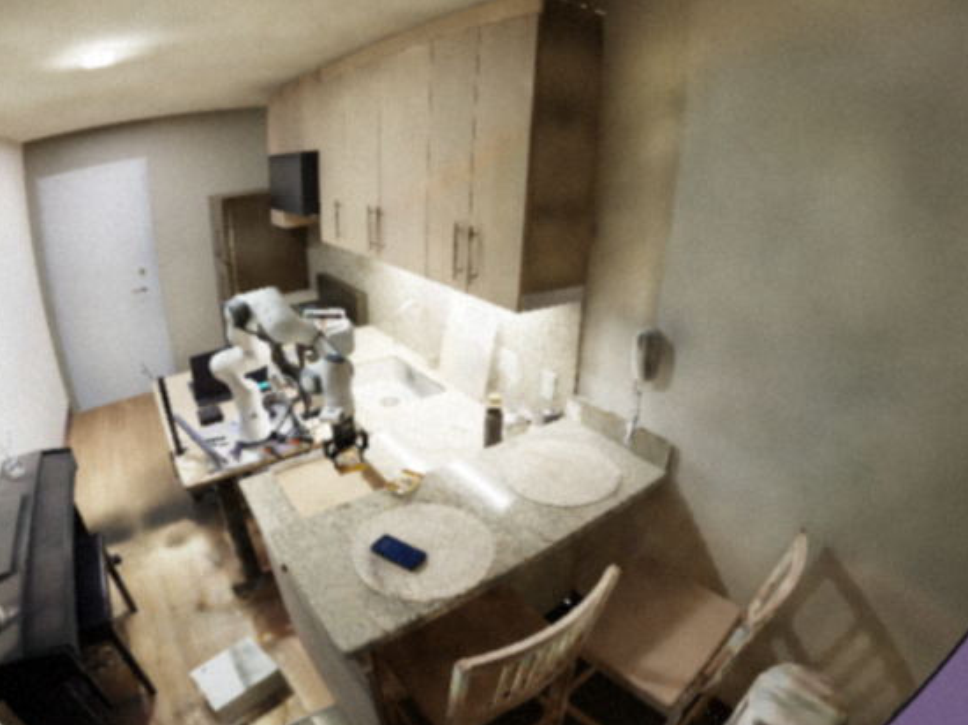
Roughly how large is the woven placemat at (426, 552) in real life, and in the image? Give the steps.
Physical size ~ 38.0 cm
Opposite edges: (350, 552), (494, 552)
Size in the image = 494 - 350 = 144 px
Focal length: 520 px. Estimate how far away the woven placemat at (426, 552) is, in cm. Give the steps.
Depth = focal length * physical size / size in the image = 520 * 38.0 / 144 = 137.2 cm
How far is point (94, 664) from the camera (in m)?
1.65
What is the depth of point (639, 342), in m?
1.56
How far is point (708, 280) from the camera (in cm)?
139.4
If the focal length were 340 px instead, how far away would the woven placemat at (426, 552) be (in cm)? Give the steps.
Depth = focal length * physical size / size in the image = 340 * 38.0 / 144 = 89.7 cm
